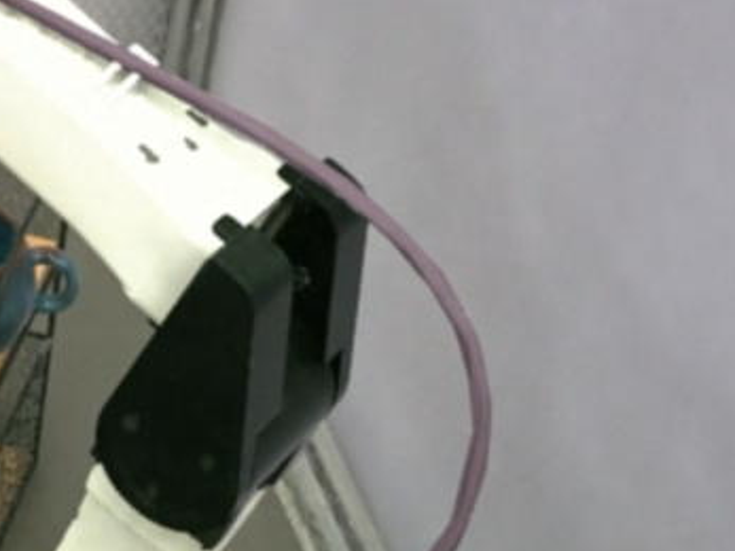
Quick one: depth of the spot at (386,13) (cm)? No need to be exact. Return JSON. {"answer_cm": 150}
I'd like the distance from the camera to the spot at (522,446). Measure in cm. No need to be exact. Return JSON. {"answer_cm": 136}
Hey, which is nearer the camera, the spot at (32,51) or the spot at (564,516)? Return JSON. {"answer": "spot at (32,51)"}
